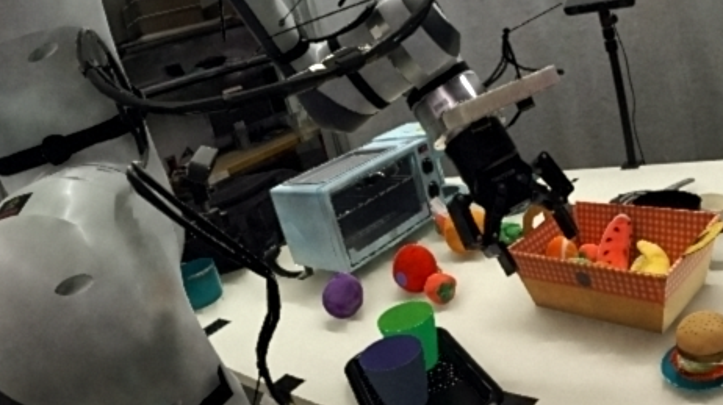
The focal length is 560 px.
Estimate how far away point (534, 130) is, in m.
1.822
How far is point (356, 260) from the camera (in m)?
1.077
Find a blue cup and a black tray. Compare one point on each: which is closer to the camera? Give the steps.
Blue cup: at (398, 372), depth ≈ 61.0 cm
Black tray: at (459, 379), depth ≈ 67.7 cm
Depths: 61.0 < 67.7
Closer to the camera: blue cup
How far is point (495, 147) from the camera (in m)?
0.594
